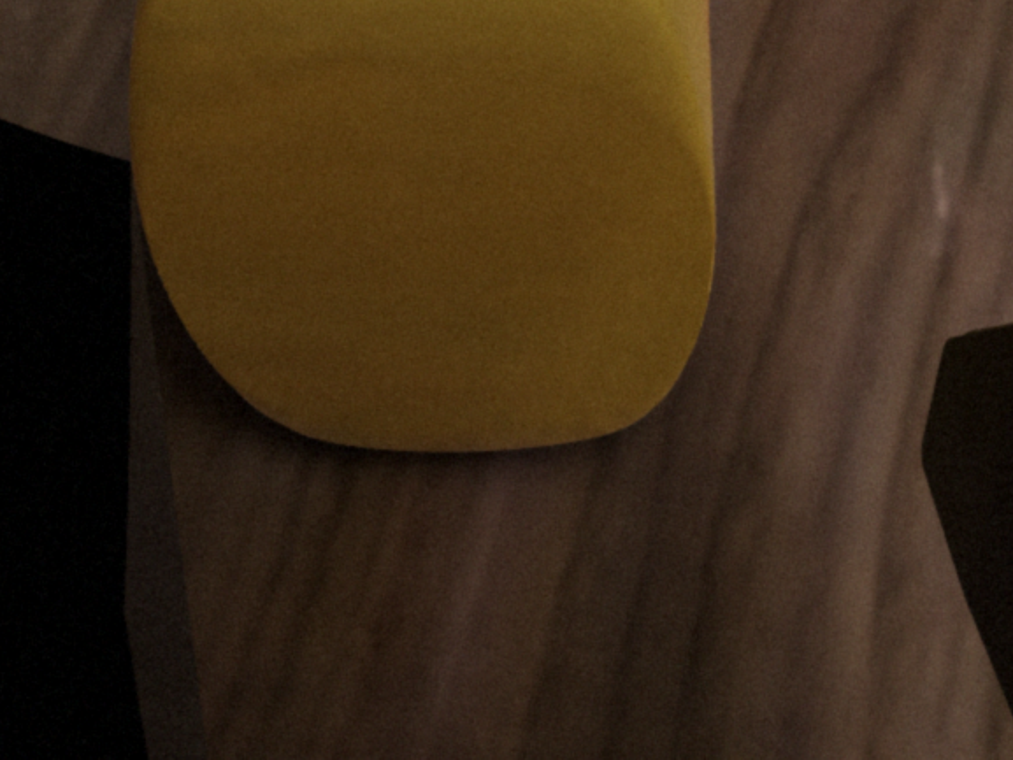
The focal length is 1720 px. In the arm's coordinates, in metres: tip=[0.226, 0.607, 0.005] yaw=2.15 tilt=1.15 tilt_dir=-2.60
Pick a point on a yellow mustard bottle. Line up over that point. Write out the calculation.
Yellow mustard bottle: at (441, 225)
Going straight down, the gripper lands at: (369, 682)
Gap right in the image ≈ 0.003 m
Gap up in the image ≈ 0.025 m
Image right, in the arm's axes = (cos(yaw), sin(yaw)) = (cos(2.15), sin(2.15)) = (-0.547, 0.837)
Image up, in the arm's axes = (-sin(yaw), cos(yaw)) = (-0.837, -0.547)
Move = gap right · image right + gap up · image up = 0.003 · (-0.547, 0.837) + 0.025 · (-0.837, -0.547) = (-0.023, -0.011) m
Target = tip + move = (0.226, 0.607) + (-0.023, -0.011) = (0.203, 0.596) m
Length of the move = √((-0.023)² + (-0.011)²) = 0.025 m
Lined up before the move (within 0.02 m)? 0.025 ≥ 0.02, so no
